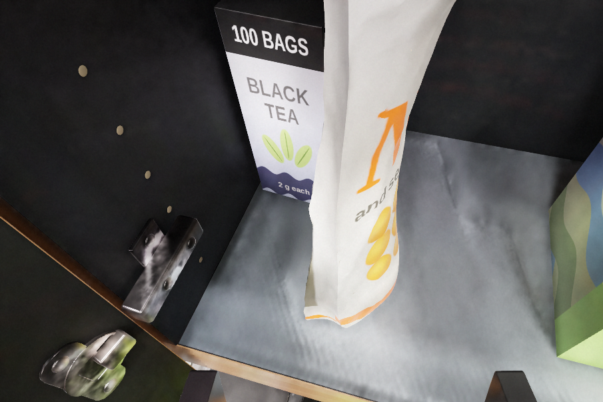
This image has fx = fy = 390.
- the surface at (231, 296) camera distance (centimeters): 30
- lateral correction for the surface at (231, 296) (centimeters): left by 9
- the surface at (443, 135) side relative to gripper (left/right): right
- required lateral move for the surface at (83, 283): left
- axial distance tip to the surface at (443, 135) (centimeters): 31
